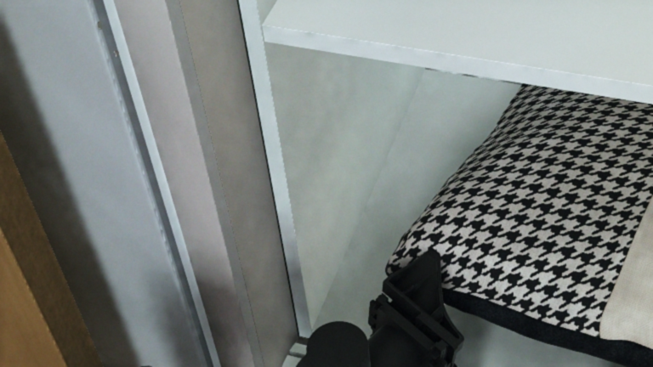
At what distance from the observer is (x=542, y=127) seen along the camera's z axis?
1170mm

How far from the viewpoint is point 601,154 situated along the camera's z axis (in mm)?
1117

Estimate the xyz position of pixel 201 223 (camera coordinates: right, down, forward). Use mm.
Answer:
(-112, 36, 915)

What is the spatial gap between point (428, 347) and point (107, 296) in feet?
1.061

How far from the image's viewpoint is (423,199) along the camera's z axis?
4.266 ft

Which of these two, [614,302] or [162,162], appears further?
[614,302]

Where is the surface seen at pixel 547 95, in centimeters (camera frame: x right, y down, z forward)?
(26.8, -10.6, 124.0)

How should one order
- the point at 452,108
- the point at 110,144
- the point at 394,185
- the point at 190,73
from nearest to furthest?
the point at 190,73
the point at 110,144
the point at 394,185
the point at 452,108

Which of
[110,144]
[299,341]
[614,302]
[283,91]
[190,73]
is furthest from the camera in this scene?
[299,341]

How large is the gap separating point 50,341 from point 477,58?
1.455 ft

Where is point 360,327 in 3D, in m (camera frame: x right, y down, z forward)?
(0.039, 0.165, 1.173)

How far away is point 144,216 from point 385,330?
0.277 metres

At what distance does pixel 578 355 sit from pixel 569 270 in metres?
0.139

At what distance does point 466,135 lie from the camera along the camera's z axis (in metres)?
1.372

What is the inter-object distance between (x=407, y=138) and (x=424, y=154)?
38 millimetres

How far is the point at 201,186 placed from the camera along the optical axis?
2.868 feet

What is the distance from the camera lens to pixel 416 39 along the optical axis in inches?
32.72

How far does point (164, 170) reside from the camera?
87.6 cm

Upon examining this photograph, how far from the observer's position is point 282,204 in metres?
1.024

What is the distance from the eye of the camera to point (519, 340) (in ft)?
3.749

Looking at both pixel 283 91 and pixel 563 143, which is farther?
pixel 563 143

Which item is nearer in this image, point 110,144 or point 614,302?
point 110,144

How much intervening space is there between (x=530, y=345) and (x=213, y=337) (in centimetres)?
35.2
